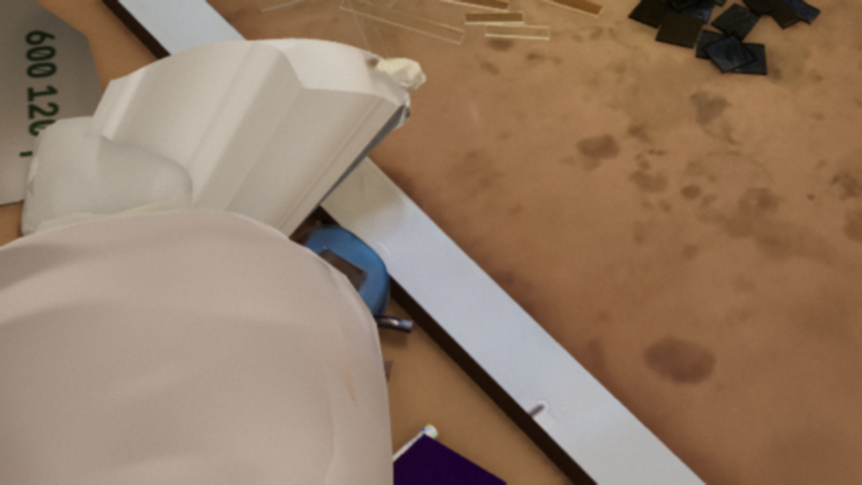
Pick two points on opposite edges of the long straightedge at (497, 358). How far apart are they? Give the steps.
Actual span ≈ 5.2 cm
Edges: (475, 382), (534, 321)
Apparent span = √((534 - 475)² + (382 - 321)²) = 85 px
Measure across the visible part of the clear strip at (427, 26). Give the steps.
Actual span ≈ 7.4 cm
Edges: (369, 9), (462, 37)
Apparent span = √((462 - 369)² + (37 - 9)²) = 97 px
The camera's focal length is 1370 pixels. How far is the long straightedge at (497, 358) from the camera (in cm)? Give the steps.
Distance = focal length · actual span / apparent span = 1370 · 5.2 / 85 = 83.8 cm
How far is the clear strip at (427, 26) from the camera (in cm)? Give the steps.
Distance = focal length · actual span / apparent span = 1370 · 7.4 / 97 = 104.5 cm
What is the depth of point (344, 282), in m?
0.743
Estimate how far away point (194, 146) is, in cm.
84.8
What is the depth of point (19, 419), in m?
0.639
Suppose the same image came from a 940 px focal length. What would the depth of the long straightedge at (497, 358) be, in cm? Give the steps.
Distance = focal length · actual span / apparent span = 940 · 5.2 / 85 = 57.5 cm
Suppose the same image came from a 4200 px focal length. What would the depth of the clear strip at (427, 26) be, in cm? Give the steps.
Distance = focal length · actual span / apparent span = 4200 · 7.4 / 97 = 320.4 cm
